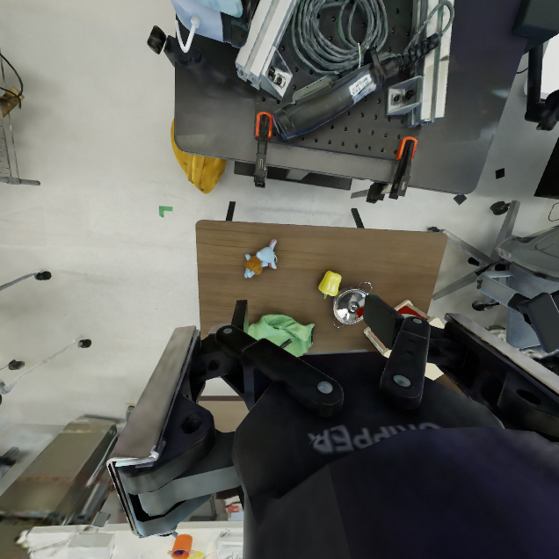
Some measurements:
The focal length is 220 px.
Tell me the distance from the viewpoint to the steel pot lid at <351, 315>. Spell it out.
Fifty-seven centimetres.
Can you tell if the plush elephant toy at <255, 263> is more than 110 centimetres away from the camera?
No.
the spot at <465, 197> vs the enabling switch at <305, 104>, which is further away
The spot at <465, 197>.
Need depth of the spot at <551, 453> from the camera. Spell it out.
Four centimetres.
Is the spot at <204, 464> out past 3 centimetres from the camera?
Yes.
Tell me the distance from the viewpoint to the spot at <289, 276>. Spell it out.
Fifty-six centimetres.
